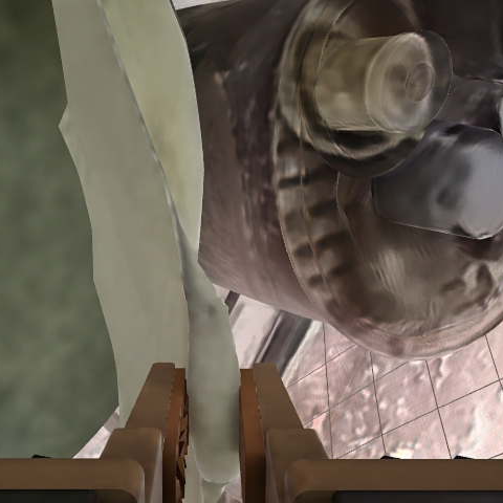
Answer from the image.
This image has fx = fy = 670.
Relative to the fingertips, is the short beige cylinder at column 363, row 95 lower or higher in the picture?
higher
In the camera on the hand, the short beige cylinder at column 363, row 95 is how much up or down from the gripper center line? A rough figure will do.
up by 6 cm
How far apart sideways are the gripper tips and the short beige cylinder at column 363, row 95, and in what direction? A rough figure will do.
right by 10 cm
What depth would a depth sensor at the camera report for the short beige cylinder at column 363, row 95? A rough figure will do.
46 cm
